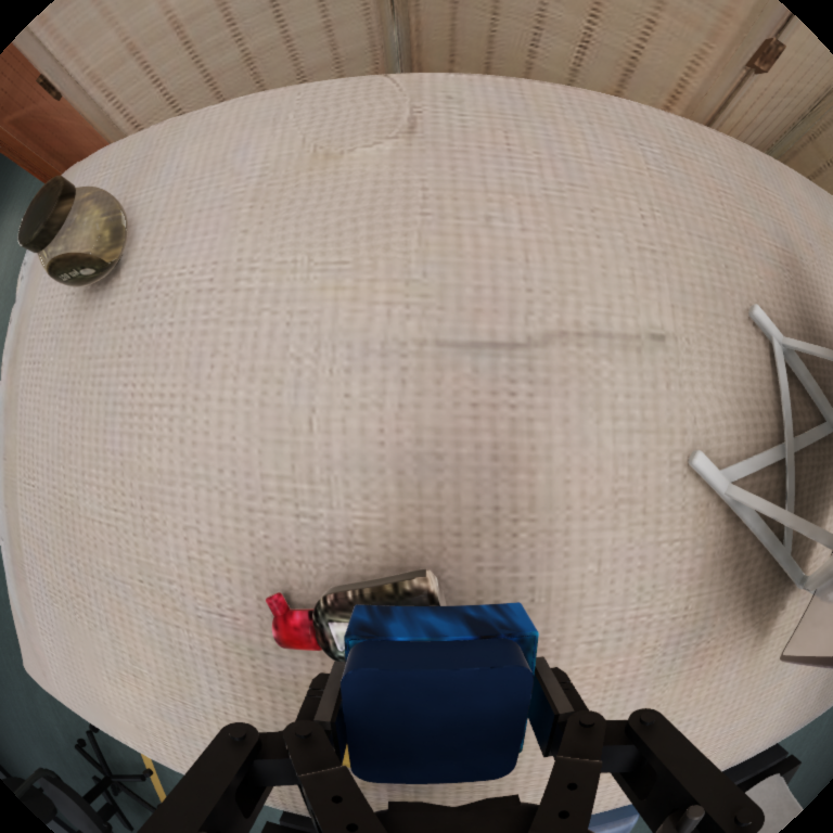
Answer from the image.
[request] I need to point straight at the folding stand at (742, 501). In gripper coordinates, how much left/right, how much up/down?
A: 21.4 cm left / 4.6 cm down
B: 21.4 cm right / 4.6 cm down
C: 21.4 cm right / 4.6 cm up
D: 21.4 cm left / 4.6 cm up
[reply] C
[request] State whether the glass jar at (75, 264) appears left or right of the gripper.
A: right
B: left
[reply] B
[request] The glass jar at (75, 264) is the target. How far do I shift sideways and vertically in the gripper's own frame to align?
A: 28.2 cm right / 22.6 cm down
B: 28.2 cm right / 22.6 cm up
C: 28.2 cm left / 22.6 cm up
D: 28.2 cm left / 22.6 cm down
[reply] C
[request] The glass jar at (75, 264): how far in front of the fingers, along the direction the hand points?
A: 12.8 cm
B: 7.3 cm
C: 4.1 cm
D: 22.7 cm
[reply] B
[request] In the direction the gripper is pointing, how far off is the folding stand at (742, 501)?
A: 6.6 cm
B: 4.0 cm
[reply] A
